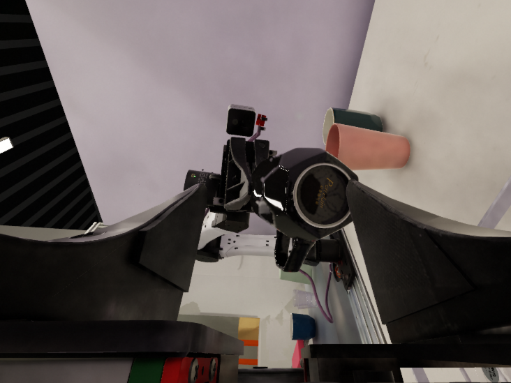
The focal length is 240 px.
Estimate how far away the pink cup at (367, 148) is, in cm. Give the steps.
Actual size ≈ 7.3 cm
Edge pixels: (363, 170), (371, 129)
Apparent size = √((371 − 363)² + (170 − 129)²) = 42 px
Distance from the camera = focal length × actual size / apparent size = 240 × 7.3 / 42 = 41.7 cm
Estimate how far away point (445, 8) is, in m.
0.366
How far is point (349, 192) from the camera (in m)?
0.145
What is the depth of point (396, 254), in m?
0.093
